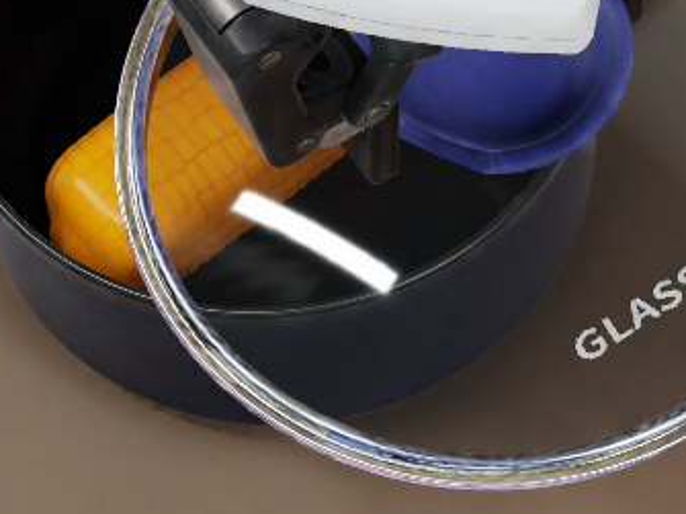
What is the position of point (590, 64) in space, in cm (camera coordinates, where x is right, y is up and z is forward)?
(5.4, 4.2, 89.5)

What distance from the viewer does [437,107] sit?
898mm

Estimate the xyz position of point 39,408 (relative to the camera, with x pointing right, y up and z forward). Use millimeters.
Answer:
(-79, -40, 1068)

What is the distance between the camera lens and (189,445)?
3.482 feet

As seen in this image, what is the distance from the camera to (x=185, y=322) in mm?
916

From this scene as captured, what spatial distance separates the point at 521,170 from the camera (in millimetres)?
879

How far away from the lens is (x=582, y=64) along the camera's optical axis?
0.898 m

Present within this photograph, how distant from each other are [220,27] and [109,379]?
0.276m

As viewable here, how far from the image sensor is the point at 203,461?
1059mm

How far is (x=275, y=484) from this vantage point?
3.464 ft

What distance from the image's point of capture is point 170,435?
1.063 m

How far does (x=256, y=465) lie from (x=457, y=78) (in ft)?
0.620

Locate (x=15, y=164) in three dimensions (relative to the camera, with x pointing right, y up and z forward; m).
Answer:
(-0.088, 0.025, 1.095)

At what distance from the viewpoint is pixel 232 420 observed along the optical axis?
1.054 metres
